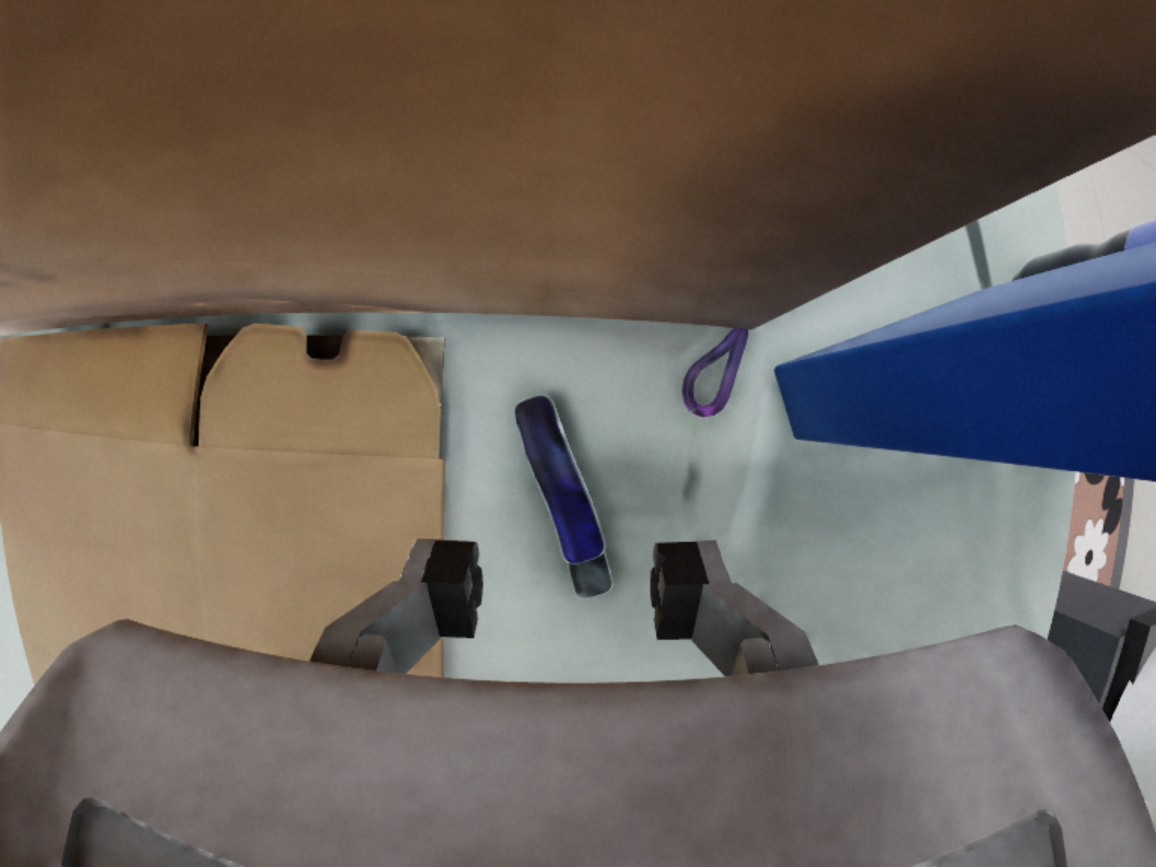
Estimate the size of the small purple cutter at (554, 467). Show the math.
Real span ≈ 8.5 cm
Edges: (529, 397), (600, 594)
Span in pixels = √((600 - 529)² + (594 - 397)²) = 209 px
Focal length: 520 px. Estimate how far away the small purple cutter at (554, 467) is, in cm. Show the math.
Depth = focal length · real span / span in pixels = 520 · 8.5 / 209 = 21.1 cm
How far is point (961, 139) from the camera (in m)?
0.049
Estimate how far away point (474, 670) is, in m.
0.220
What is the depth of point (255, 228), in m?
0.100
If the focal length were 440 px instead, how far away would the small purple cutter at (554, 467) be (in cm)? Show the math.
Depth = focal length · real span / span in pixels = 440 · 8.5 / 209 = 17.9 cm
